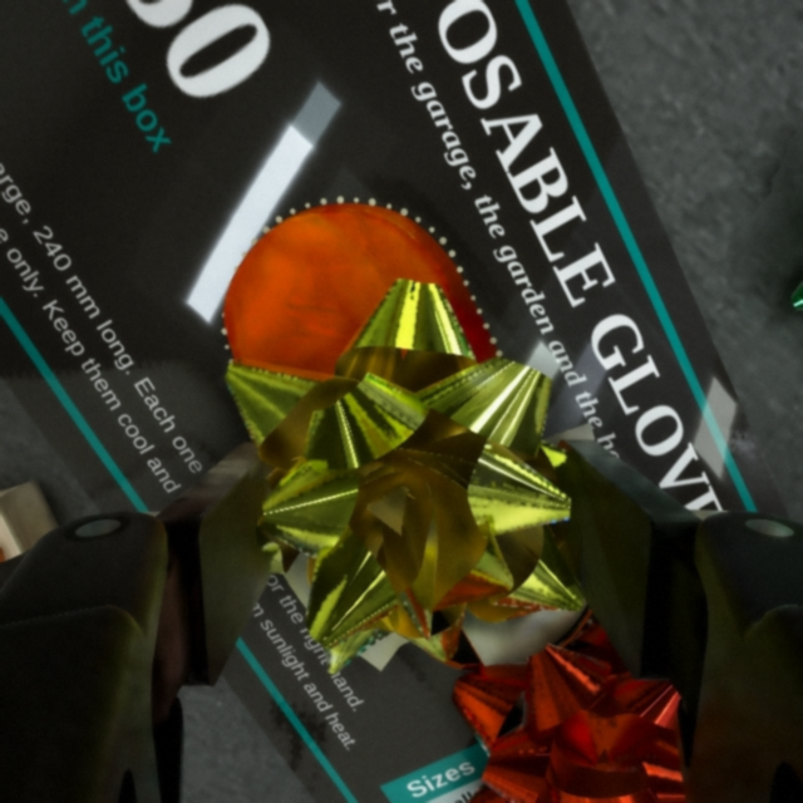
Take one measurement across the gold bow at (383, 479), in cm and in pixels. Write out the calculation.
Real size ≈ 4.2 cm
Opposite edges: (256, 512), (541, 439)
Apparent size = √((541 - 256)² + (512 - 439)²) = 294 px
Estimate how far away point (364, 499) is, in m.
0.091
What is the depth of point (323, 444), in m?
0.071
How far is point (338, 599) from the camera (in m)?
0.075
